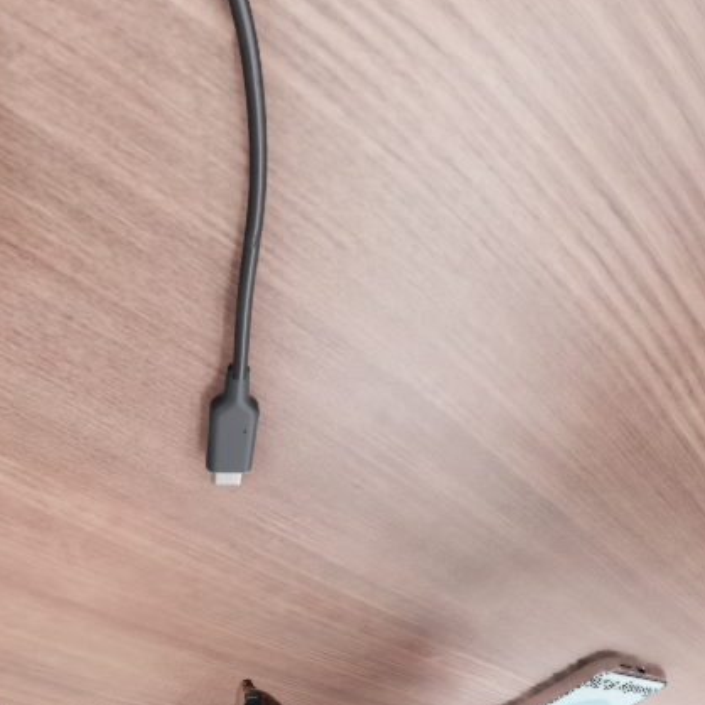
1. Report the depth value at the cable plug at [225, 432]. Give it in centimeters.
approximately 18.1 centimeters
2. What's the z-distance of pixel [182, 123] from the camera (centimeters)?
approximately 13.6 centimeters
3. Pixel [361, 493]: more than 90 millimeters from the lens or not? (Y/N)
Y
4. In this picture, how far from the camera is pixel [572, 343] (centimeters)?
approximately 19.1 centimeters
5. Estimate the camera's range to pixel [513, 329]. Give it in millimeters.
approximately 185 millimeters
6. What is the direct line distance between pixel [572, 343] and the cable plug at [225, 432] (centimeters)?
approximately 9.1 centimeters
